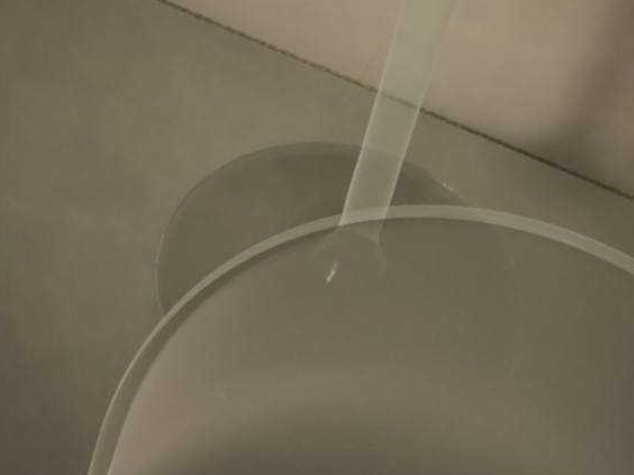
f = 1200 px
Is the point at (48, 319) in excess of 0.17 m from the lens? Answer yes or no.
Yes
How far is the point at (623, 61) to the point at (119, 142)? (in meters) Number only.
0.110
camera to the point at (28, 263) distance pls
(in meters) Number only.
0.240
How much distance separates the camera from the point at (455, 115)? (in meters) Number only.
0.282
